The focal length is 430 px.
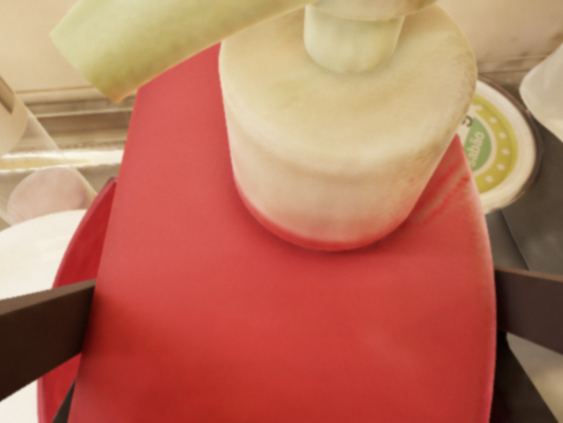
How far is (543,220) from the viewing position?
326 millimetres

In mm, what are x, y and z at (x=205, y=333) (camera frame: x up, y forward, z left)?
(-19, 65, 12)

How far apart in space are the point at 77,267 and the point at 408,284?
123 mm

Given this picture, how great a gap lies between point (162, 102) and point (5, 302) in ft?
0.157

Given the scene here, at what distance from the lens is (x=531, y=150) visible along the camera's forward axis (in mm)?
306

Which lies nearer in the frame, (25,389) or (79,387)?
(79,387)

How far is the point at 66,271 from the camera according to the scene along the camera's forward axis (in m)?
0.143

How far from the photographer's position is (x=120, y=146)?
15.35 inches

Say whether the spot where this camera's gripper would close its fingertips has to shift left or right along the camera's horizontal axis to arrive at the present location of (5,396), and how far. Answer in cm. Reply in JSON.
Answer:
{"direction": "left", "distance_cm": 3.4}

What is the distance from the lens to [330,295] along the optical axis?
0.224ft

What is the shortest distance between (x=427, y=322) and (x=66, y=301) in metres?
0.054

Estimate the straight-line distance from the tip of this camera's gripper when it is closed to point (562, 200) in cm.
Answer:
28.5

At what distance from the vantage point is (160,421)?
0.060m

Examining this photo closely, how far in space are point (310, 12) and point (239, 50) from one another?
0.035ft

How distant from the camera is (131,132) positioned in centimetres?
8.2

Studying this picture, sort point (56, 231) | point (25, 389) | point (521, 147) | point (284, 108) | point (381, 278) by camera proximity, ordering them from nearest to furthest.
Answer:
point (284, 108)
point (381, 278)
point (25, 389)
point (56, 231)
point (521, 147)

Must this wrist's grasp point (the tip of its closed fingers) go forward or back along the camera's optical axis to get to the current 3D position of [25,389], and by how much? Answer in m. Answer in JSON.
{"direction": "forward", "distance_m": 0.123}

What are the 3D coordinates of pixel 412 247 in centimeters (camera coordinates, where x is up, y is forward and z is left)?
(-0.6, 7.2, -2.2)

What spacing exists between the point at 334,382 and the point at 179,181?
4.3 cm

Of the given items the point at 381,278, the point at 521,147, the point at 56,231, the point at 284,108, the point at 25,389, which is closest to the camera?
the point at 284,108

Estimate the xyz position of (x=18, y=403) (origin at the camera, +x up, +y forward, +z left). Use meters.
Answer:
(-0.097, 0.213, 0.133)

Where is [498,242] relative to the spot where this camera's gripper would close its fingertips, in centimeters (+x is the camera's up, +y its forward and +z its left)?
(-0.8, 27.7, -18.3)

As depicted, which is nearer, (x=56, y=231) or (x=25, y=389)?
(x=25, y=389)

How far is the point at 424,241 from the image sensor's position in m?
0.073

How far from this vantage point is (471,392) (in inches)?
2.45

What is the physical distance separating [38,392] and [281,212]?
0.354 feet

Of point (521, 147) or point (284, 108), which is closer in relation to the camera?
point (284, 108)
